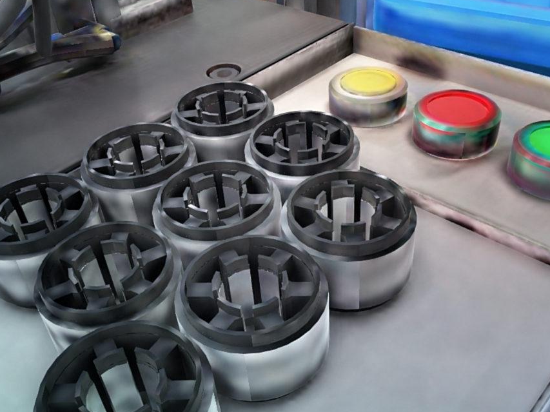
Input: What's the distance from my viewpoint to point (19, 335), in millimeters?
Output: 159 mm
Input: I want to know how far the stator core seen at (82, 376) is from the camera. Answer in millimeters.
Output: 118 mm
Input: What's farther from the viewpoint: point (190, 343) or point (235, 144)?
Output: Point (235, 144)
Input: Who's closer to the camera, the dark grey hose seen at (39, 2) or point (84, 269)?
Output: Point (84, 269)
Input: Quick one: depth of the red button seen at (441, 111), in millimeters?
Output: 210 mm
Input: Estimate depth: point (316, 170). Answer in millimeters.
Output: 173 mm
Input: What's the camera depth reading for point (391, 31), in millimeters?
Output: 265 mm
